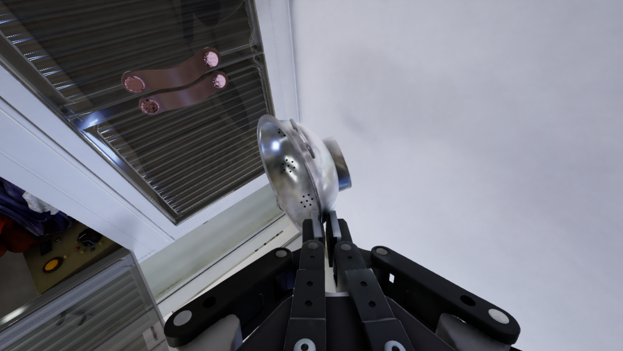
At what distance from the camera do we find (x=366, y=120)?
0.862 feet

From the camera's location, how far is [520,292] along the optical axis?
218 millimetres

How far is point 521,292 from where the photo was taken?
0.217 meters

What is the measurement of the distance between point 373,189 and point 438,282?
0.765ft

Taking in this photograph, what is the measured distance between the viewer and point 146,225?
309 millimetres

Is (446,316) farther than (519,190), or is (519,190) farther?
(519,190)

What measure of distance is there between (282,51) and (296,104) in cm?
8.4

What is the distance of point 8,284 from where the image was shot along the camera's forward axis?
1.097ft

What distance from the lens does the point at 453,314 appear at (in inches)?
3.34

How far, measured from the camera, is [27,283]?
335 mm

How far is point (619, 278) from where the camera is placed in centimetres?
15.1

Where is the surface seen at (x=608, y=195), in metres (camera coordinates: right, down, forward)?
(0.180, 0.012, 0.135)

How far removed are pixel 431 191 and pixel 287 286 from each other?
7.67 inches

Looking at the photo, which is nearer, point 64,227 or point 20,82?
point 20,82

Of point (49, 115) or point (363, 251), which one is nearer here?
point (363, 251)

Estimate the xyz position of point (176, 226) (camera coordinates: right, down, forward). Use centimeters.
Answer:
(-21.0, 7.9, 34.6)

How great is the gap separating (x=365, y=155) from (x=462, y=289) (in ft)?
0.719
